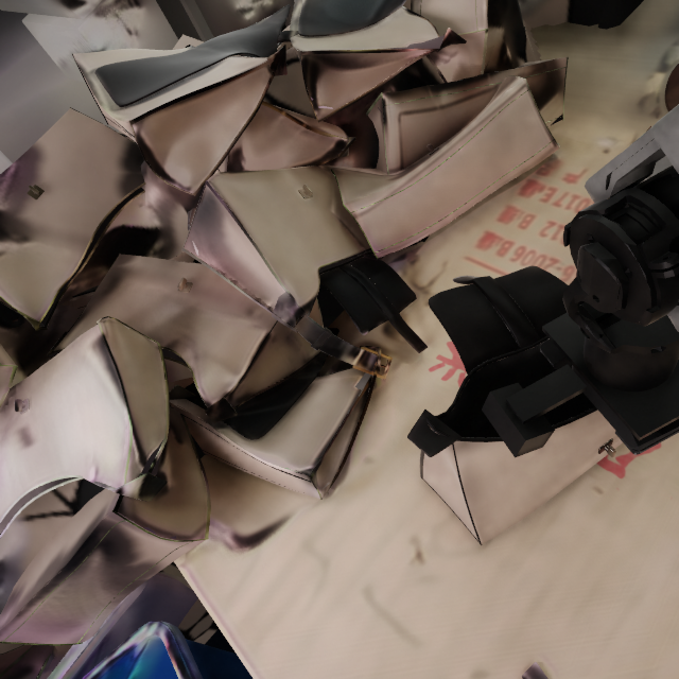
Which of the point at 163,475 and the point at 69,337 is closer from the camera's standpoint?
the point at 163,475

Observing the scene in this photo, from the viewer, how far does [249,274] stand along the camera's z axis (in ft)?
1.924

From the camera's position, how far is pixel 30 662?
2.166 ft

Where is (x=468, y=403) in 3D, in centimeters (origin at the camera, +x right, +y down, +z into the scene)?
(12.0, 6.0, 49.9)

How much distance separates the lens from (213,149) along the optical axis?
600mm

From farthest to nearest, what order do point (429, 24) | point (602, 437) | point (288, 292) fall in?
1. point (429, 24)
2. point (288, 292)
3. point (602, 437)

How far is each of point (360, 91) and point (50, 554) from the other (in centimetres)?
65.3

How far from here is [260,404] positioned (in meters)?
0.618

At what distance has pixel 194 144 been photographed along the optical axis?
0.589 m

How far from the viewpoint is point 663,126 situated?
22.1 cm

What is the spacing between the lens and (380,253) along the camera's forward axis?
699 millimetres

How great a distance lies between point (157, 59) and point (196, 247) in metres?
0.275

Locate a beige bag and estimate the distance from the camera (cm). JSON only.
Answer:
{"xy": [196, 120], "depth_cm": 57.4}

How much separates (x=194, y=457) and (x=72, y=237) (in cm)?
37.3

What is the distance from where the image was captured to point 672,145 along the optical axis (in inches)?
8.65

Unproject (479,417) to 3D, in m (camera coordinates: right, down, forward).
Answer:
(0.142, 0.080, 0.548)

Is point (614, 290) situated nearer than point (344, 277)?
Yes

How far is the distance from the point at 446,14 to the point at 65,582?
0.792 metres
